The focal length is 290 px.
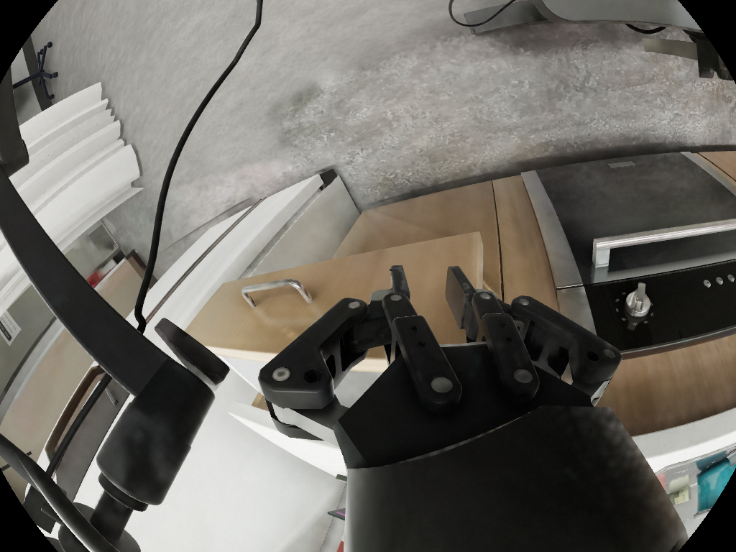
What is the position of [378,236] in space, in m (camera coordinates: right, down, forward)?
(0.029, -0.108, 0.785)

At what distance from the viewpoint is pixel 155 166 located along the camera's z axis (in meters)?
1.311

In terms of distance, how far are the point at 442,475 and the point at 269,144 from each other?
1.220m

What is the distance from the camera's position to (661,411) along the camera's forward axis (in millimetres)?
173

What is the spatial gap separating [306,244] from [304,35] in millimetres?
719

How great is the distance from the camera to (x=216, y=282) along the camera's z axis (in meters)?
0.556

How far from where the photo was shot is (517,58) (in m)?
0.577

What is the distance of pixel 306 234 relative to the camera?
83.1 centimetres

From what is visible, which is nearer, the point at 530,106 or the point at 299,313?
the point at 299,313

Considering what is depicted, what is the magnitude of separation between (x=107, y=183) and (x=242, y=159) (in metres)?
0.970

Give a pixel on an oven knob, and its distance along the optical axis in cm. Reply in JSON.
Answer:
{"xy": [640, 302], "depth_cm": 23.8}

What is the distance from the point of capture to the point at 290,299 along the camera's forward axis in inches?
12.86

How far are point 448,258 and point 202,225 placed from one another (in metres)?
1.692

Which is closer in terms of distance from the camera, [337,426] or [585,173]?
[337,426]

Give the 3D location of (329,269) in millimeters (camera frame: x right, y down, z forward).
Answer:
(-46, -7, 340)

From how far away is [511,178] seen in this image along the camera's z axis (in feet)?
2.385

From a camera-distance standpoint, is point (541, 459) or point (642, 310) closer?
point (541, 459)

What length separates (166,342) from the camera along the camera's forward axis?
10.1 cm
